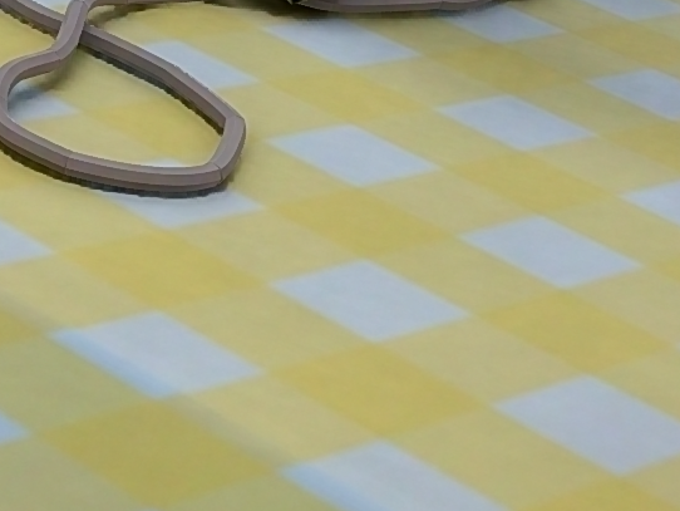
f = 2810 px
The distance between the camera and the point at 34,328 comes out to 19 inches.
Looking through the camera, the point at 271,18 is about 27 inches away.
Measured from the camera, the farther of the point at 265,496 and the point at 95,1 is the point at 95,1.
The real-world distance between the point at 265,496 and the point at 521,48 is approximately 11 inches.
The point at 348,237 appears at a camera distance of 22 inches.
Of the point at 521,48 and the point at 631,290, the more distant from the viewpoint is the point at 521,48.
